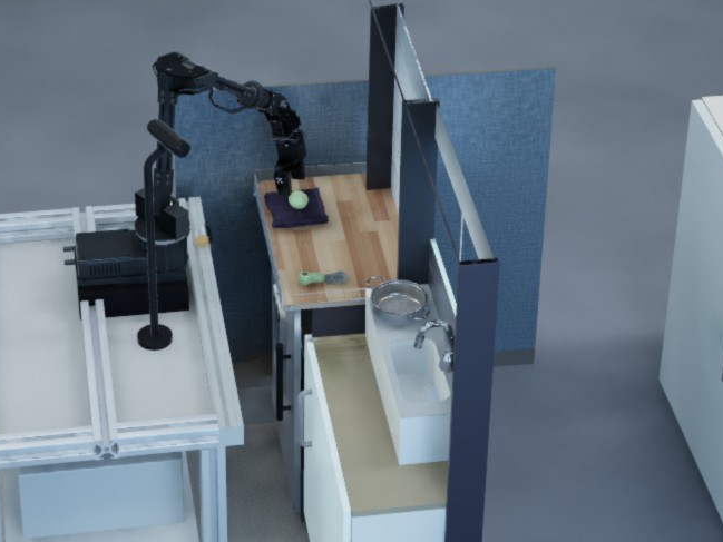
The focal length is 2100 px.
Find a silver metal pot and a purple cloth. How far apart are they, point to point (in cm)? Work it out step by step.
Silver metal pot: pixel (390, 304), depth ≈ 357.4 cm
Purple cloth: pixel (314, 217), depth ≈ 380.9 cm
Gap across the image ≈ 19.1 cm
Depth gap = 380.9 − 357.4 = 23.5 cm
Straight-line distance = √(gap across the image² + depth gap²) = √(19.1² + 23.5²) = 30.3 cm
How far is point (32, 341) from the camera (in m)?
3.588
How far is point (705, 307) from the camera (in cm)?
386.0
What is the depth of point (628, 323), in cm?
442.7
